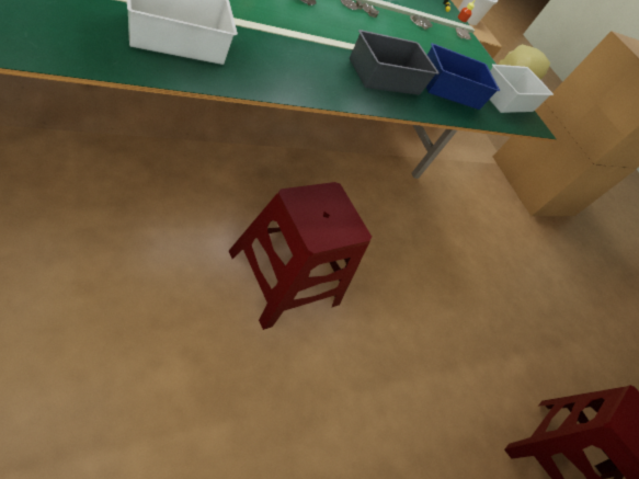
line length the spot at pixel (374,157) to the parts bin near (180,26):
1.61 m
depth reading for the spot at pixel (252,367):
1.68 m
depth order the parts bin near (180,26) vs the spot at pixel (100,89) - farther:
the spot at pixel (100,89)
